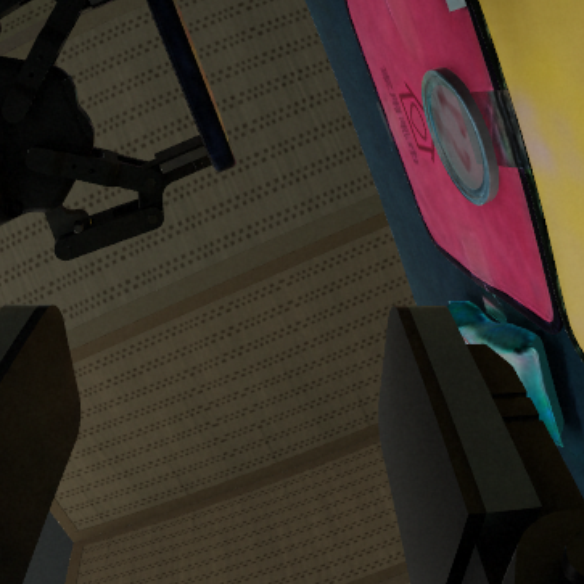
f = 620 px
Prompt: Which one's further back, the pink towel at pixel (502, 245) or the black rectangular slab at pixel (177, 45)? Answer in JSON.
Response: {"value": "pink towel"}

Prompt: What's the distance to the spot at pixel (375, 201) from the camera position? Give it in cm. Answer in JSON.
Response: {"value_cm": 129.9}

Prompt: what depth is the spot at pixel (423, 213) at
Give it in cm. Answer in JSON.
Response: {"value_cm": 64.2}

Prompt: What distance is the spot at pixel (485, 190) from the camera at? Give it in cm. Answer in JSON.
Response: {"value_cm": 41.2}

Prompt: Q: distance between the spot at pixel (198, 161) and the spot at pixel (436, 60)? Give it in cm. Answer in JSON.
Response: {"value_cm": 21.1}

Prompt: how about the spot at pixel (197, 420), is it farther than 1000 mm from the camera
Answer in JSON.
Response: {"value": true}

